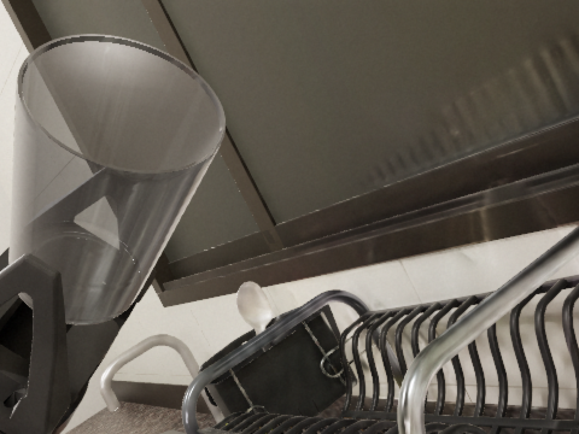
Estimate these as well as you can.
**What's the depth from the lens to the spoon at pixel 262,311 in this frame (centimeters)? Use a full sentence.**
The range from the camera to the spoon at pixel 262,311 is 89.8 cm.

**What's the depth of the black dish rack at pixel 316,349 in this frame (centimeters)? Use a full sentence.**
The range from the camera to the black dish rack at pixel 316,349 is 88.1 cm.

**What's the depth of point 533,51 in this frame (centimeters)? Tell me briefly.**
The range from the camera to point 533,51 is 63.5 cm.

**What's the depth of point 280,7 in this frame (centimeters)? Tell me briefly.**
The range from the camera to point 280,7 is 86.4 cm.

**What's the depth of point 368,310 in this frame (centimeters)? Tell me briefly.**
The range from the camera to point 368,310 is 90.2 cm.

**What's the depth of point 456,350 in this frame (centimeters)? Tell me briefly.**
The range from the camera to point 456,350 is 44.8 cm.

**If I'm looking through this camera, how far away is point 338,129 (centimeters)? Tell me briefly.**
From the lens, point 338,129 is about 88.2 cm away.

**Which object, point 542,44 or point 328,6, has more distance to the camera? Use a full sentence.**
Of point 542,44 and point 328,6, the more distant from the viewpoint is point 328,6.

